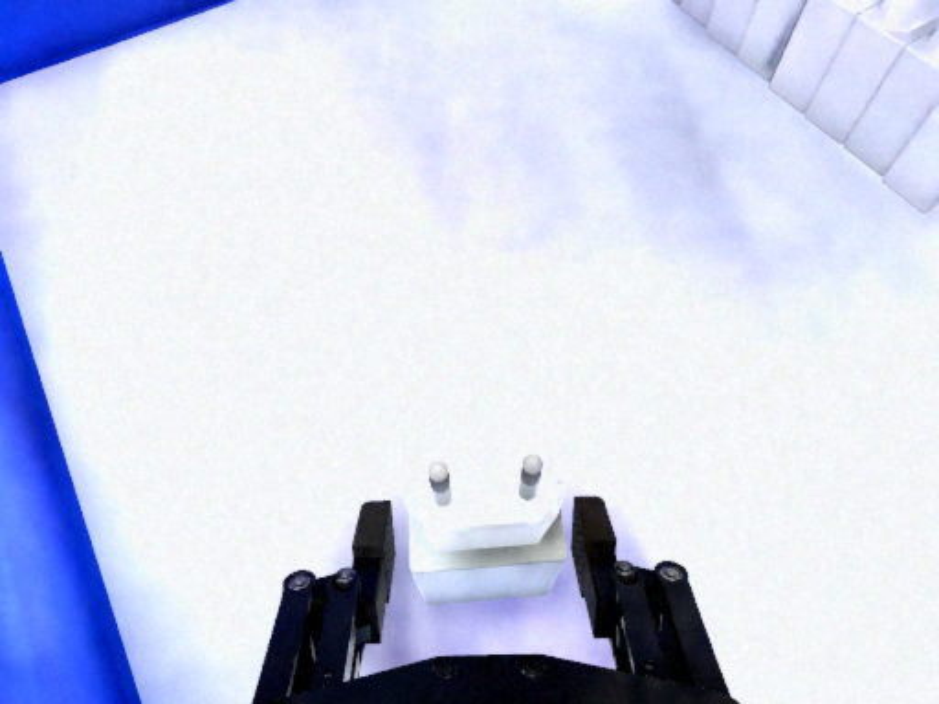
Fingertips to the surface at (551,226): how far (centimeters)? Answer in JSON. Answer: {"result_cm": 14}
What is the remaining forward travel for the fingers to reach the surface at (184,2) (centimeters)? Answer in JSON. Answer: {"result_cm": 25}
Along the approach vector, what's the offset from the TCP to the surface at (109,198) (centimeters)? Answer in JSON. Answer: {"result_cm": 14}
how about the surface at (184,2), up or down from the gripper's centerline in the gripper cam? Answer in JSON. Answer: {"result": "up"}
Operator question: is the surface at (184,2) on the right of the gripper? Answer in JSON. Answer: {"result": false}
Tell me the horizontal and vertical moves to align the end effector with the surface at (109,198). In centimeters, please. Answer in JSON. Positive means right and down. Answer: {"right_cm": -16, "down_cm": -6}
